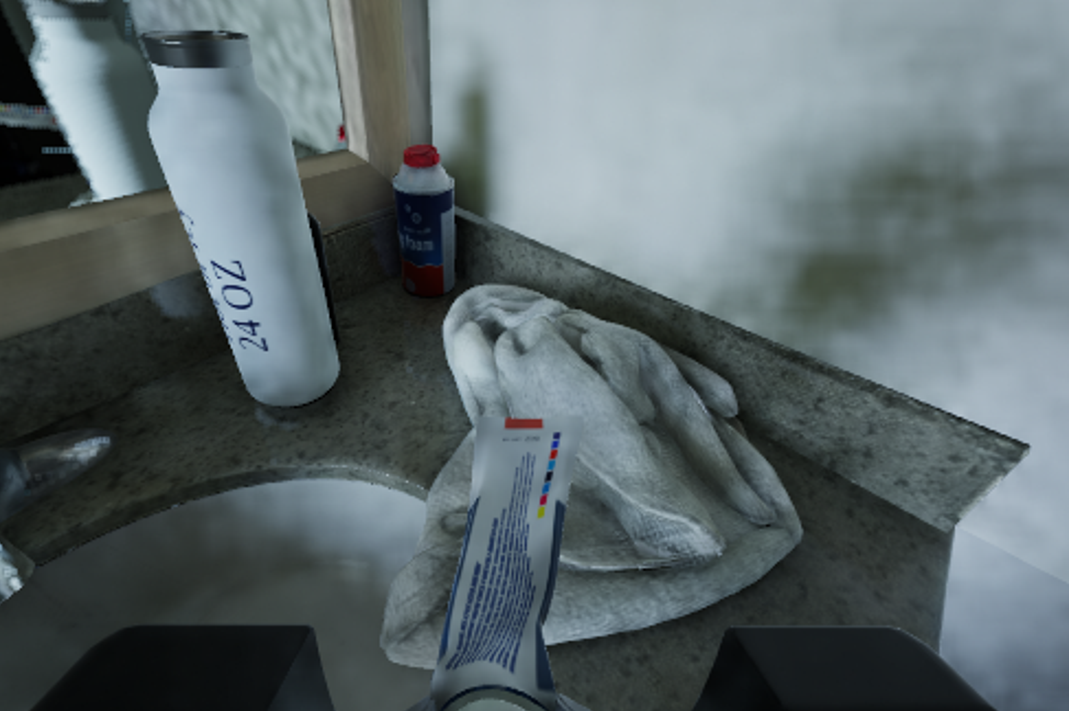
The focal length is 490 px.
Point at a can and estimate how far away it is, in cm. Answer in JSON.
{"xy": [429, 207], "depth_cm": 48.0}
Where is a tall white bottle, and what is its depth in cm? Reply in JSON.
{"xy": [242, 268], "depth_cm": 31.0}
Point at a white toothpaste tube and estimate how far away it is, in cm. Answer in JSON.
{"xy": [510, 611], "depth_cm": 15.7}
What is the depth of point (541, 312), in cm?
40.5
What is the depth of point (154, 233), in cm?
36.7
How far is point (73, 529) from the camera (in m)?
0.31
